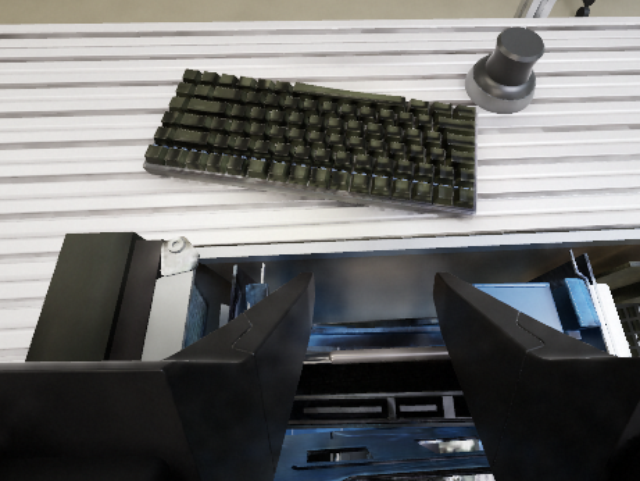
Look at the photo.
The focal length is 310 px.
Based on the photo, the length of the black keyboard is estimated at 0.301 metres.
The camera sees the black keyboard at a depth of 0.295 metres.
